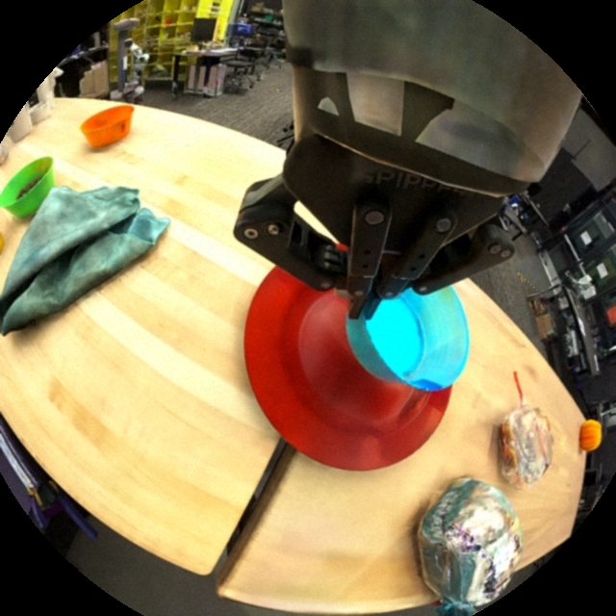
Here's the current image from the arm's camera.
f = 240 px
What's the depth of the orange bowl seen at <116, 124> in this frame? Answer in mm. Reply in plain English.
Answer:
The camera is 240 mm from the orange bowl seen at <116, 124>.
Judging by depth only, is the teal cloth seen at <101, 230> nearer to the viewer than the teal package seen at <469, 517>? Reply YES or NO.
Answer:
NO
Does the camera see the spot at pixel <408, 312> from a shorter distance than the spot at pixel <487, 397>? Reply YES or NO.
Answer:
YES
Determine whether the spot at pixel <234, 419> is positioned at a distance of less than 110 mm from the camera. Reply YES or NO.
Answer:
NO
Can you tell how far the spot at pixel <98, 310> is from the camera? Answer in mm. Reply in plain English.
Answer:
Depth: 185 mm.
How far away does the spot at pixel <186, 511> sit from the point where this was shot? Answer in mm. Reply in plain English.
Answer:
The spot at pixel <186, 511> sits about 142 mm away.
